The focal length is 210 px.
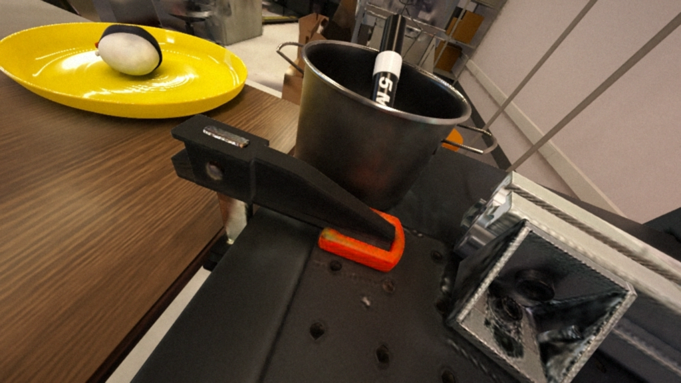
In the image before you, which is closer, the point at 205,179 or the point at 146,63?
the point at 205,179

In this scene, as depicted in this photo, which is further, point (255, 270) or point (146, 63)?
point (146, 63)

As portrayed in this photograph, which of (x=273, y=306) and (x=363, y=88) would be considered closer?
(x=273, y=306)

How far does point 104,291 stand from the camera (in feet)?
0.339

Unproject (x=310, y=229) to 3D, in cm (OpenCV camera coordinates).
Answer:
(-1.6, 2.1, 11.9)

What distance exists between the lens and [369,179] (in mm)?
115

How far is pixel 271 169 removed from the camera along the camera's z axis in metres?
0.085

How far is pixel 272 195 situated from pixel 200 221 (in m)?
0.076

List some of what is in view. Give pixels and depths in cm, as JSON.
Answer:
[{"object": "black orange clamp", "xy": [374, 232], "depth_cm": 9.6}, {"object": "metal pot", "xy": [335, 108], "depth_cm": 9.6}]

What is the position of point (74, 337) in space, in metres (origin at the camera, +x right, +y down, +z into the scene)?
(-0.113, 0.062, 0.091)

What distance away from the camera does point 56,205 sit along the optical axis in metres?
0.123

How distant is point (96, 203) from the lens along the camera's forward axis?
0.425 feet

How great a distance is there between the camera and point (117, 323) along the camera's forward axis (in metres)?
0.097

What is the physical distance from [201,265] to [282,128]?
5.96 inches

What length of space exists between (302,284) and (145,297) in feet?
0.279

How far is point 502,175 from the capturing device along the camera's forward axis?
222 mm

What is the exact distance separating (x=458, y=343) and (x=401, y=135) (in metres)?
0.089

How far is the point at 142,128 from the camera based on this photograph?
17.9 cm
